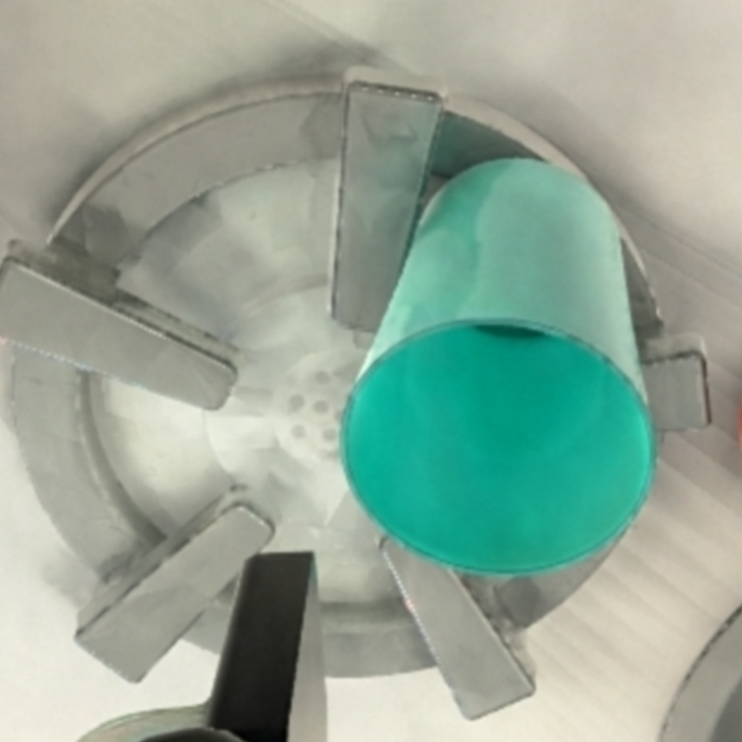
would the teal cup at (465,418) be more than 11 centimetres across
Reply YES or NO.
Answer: NO
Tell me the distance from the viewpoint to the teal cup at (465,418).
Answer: I'd estimate 0.275 metres.
